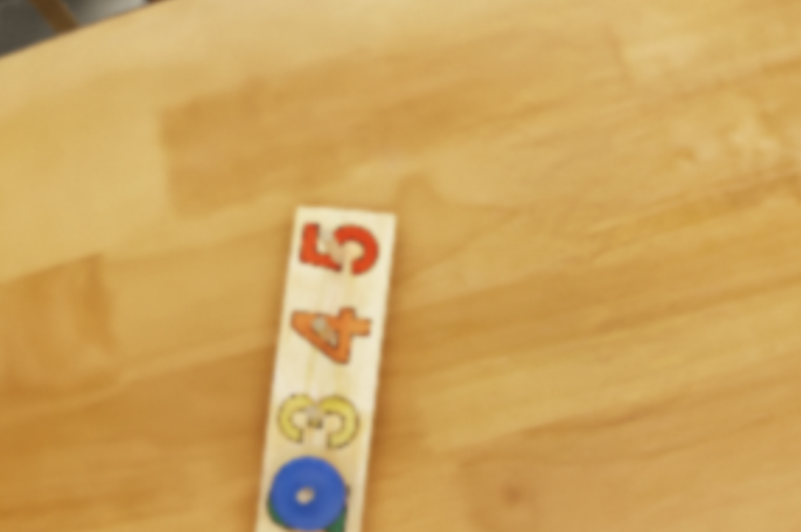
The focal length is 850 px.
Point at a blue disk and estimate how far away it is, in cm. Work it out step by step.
Position in the image: (309, 477)
Edges: (272, 494), (346, 494)
Span in pixels = 346 - 272 = 74 px
Actual span ≈ 3.8 cm
Distance from the camera = focal length · actual span / span in pixels = 850 · 3.8 / 74 = 43.6 cm
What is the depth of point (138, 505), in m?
0.440
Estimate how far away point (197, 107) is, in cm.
47.2
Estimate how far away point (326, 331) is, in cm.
40.4
